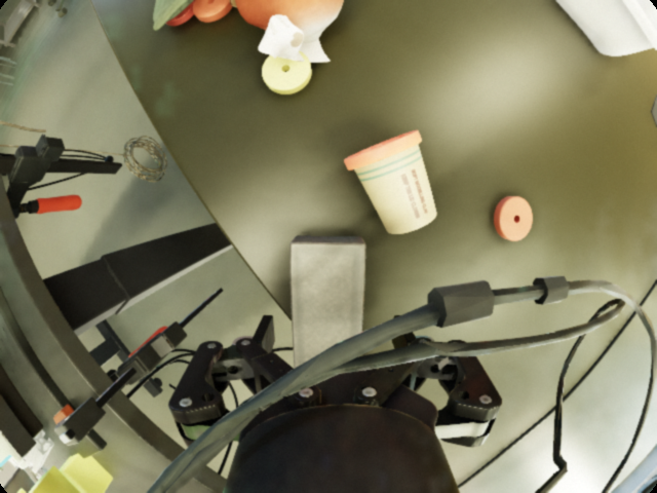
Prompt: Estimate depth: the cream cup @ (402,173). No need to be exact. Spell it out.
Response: Fifteen centimetres

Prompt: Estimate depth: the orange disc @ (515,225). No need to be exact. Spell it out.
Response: Nineteen centimetres

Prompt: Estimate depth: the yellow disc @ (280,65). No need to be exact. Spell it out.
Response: Seventeen centimetres

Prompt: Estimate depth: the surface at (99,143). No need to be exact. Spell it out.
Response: Eighty-nine centimetres

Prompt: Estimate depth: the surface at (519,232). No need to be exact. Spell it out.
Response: Nineteen centimetres

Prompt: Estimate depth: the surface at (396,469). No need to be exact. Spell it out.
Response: Five centimetres

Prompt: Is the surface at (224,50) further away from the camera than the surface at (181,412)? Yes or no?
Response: Yes

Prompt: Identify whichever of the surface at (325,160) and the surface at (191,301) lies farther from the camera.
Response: The surface at (191,301)

